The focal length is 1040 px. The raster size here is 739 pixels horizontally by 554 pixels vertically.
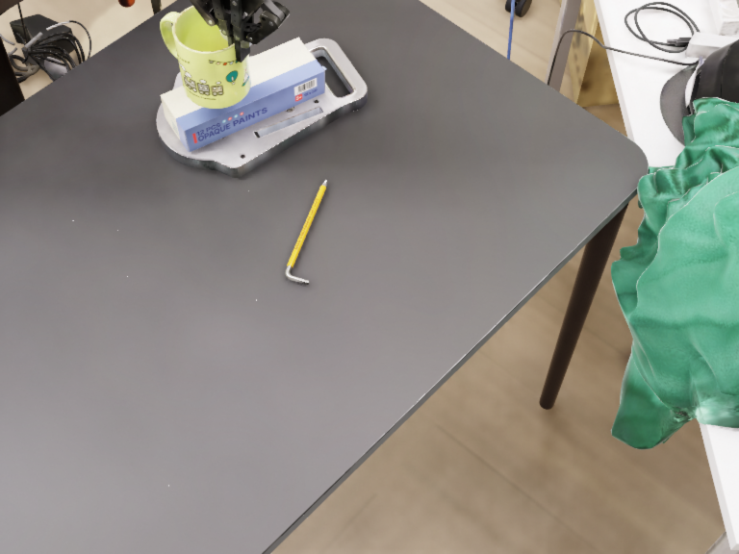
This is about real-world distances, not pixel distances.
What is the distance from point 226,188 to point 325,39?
0.276 meters

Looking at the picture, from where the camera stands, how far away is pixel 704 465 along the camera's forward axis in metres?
1.961

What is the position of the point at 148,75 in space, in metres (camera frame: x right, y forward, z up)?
(-0.309, 1.454, 0.282)

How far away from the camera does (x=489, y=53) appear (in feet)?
4.868

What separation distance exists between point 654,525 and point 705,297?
0.812 meters

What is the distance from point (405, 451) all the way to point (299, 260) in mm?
780

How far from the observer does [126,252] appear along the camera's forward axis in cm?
129.4

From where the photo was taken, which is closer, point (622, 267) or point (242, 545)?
point (242, 545)

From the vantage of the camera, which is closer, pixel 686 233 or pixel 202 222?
pixel 686 233

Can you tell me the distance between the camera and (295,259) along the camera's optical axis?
1285mm

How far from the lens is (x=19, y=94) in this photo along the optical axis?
5.178 feet

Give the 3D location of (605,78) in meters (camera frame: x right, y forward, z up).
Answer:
(0.537, 2.365, 0.452)

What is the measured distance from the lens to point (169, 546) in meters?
1.095

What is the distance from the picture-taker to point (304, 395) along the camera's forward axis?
119.1cm

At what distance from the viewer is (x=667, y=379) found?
4.108 ft

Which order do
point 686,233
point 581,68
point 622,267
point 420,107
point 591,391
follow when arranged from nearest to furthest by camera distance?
point 686,233 < point 622,267 < point 420,107 < point 591,391 < point 581,68

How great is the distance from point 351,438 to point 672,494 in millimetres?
987
